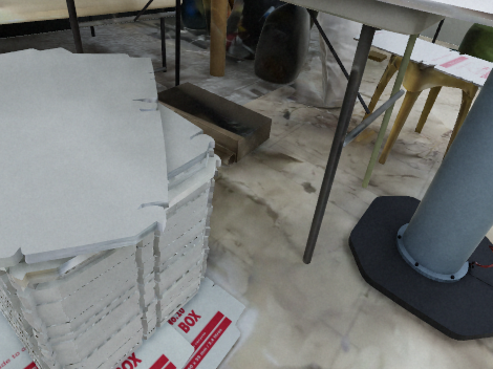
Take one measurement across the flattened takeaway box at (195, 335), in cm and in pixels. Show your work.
Actual size ≈ 15.5 cm
Endpoints: (171, 317), (224, 356)
Size in the image = sqrt((224 - 171)^2 + (356 - 317)^2) = 66 px
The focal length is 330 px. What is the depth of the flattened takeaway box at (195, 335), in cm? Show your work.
Distance = focal length * actual size / size in the image = 330 * 15.5 / 66 = 77.5 cm
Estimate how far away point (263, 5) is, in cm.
213.1
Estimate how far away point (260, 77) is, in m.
2.009
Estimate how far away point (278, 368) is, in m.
0.716
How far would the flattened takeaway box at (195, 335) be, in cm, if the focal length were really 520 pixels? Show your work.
Distance = focal length * actual size / size in the image = 520 * 15.5 / 66 = 122.1 cm
